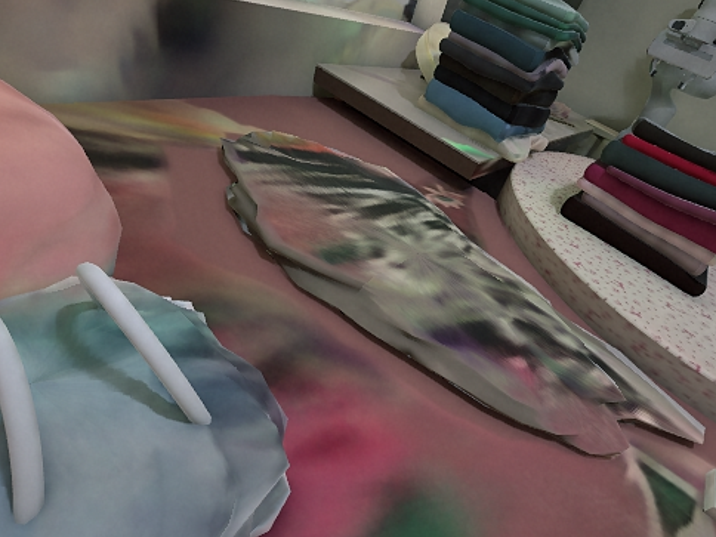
Give me the range from the camera to the surface at column 666, row 5. Tell me briefly.

About 1.635 meters.

How far does the camera sit from the surface at column 601, row 437? Tell me briefly.

About 0.515 meters from the camera.

What's the distance to the surface at column 522, row 428 from the camera position? Tell me briefly.

About 0.517 meters.

i need the depth for the surface at column 623, row 410
Tell me briefly.

Depth: 0.561 meters.

Which is farther out, the surface at column 493, row 33 or the surface at column 256, row 519? Tell me briefly.

The surface at column 493, row 33, by depth.

how far away is the surface at column 312, row 448 from the camera in this shot
Tell me briefly.

Maybe 0.432 meters.

